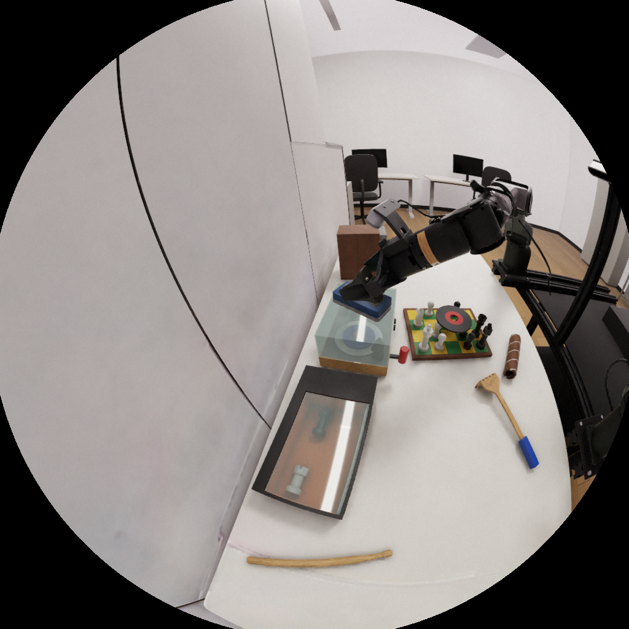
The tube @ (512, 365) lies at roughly 32.4 cm from the camera.
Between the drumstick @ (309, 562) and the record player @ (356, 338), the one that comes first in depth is the drumstick.
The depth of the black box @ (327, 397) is 34.5 cm.
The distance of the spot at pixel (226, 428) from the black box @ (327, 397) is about 16.5 cm.
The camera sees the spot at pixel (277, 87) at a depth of 29.1 cm.
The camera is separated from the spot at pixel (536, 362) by 33.4 cm.
